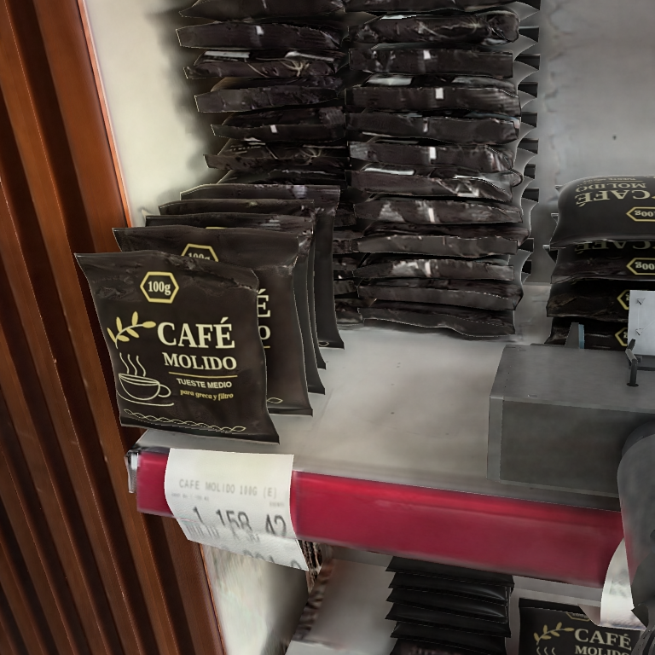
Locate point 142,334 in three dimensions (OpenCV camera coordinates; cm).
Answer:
(-10.7, 0.4, 41.9)

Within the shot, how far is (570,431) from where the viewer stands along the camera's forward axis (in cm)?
32.4

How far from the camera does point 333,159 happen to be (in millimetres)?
505

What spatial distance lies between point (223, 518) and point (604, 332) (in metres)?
0.283

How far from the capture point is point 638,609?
0.231m

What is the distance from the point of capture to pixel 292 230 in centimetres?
44.7

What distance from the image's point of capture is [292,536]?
41.1 centimetres

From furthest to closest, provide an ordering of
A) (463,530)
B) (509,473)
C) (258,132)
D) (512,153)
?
(258,132) > (512,153) > (463,530) > (509,473)

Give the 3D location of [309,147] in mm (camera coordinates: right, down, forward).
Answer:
(-13, -129, 521)

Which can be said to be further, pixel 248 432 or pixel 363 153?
pixel 363 153

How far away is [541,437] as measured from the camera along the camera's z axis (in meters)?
0.329

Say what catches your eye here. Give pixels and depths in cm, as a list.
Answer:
- black coffee bag (172, 352): 41.8 cm
- red price rail (481, 522): 38.1 cm

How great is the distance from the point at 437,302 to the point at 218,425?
0.191 meters

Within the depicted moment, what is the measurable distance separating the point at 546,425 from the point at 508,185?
213 mm

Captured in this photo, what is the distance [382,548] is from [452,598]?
332mm

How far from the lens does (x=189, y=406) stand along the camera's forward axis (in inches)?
17.10

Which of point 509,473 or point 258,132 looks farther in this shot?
point 258,132

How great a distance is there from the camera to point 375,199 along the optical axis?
522 mm
